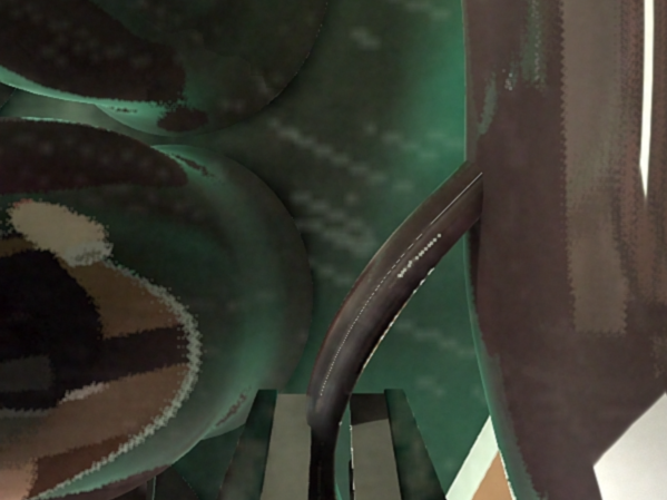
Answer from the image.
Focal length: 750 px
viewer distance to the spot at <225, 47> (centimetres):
25.7
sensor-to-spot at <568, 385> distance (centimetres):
12.1
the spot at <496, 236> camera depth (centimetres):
13.2
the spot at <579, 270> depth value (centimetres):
11.4
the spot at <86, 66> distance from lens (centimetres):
22.0
